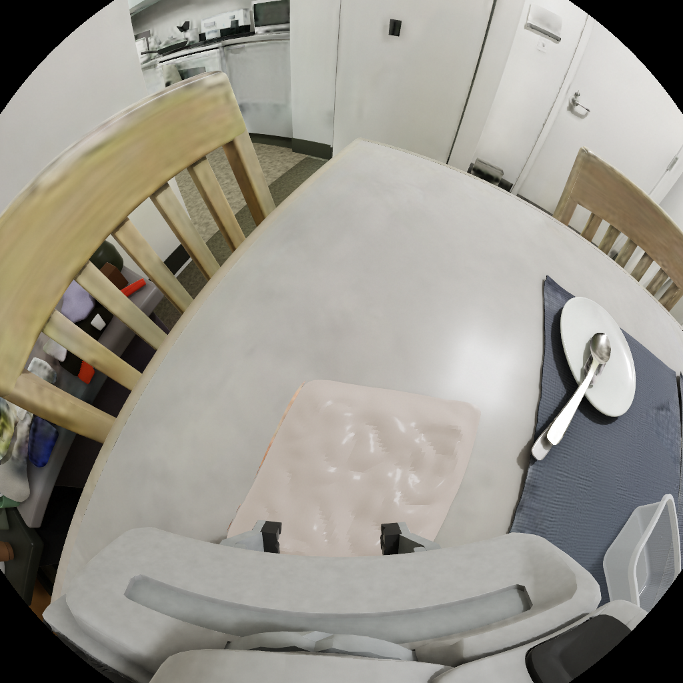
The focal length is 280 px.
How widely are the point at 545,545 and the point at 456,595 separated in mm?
48

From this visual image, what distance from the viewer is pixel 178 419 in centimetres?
17.8

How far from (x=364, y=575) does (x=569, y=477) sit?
206mm

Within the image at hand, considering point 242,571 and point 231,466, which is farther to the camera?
point 231,466

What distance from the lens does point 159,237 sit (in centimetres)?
94.2

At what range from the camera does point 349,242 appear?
26.1 centimetres

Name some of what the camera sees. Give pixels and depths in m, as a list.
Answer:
- chair (201, 107): 0.218 m
- silver spoon (556, 429): 0.170 m

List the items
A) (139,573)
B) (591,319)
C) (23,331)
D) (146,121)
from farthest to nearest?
1. (591,319)
2. (146,121)
3. (23,331)
4. (139,573)

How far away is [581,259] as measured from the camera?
0.29 metres

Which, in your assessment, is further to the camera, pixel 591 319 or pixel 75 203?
pixel 591 319

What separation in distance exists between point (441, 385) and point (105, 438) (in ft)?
1.13

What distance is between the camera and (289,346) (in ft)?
0.69

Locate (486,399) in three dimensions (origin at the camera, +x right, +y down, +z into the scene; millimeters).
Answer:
(114, 46, 198)

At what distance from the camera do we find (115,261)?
1.891ft

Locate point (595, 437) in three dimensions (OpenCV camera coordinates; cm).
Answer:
(24.2, 9.1, 18.1)

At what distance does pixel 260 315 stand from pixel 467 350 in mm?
171

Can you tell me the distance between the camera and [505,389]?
0.20m

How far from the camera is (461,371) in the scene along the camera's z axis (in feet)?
0.68
